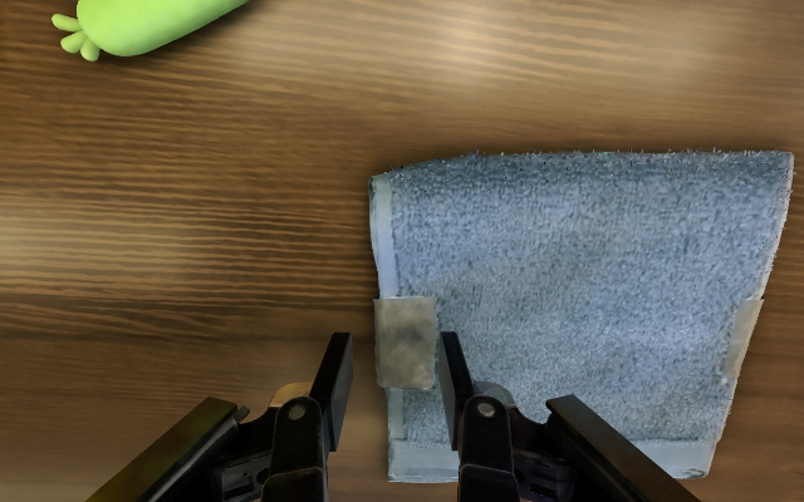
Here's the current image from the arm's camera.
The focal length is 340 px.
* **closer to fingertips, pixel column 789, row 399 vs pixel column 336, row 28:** pixel column 336, row 28
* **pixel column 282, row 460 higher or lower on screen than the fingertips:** lower
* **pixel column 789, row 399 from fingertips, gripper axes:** right by 19.9cm, then down by 4.4cm, then forward by 2.0cm
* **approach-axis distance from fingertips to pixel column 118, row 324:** 2.3cm
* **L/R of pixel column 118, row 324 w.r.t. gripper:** left
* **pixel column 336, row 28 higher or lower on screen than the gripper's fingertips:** higher
